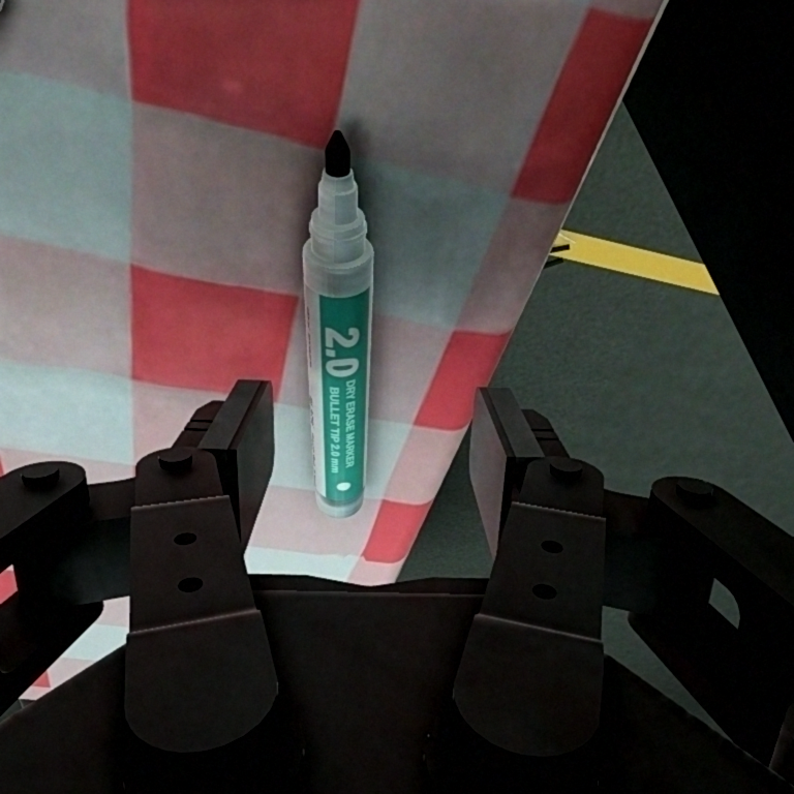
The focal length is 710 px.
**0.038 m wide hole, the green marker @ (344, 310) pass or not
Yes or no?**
yes

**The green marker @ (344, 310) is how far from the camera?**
about 0.164 m

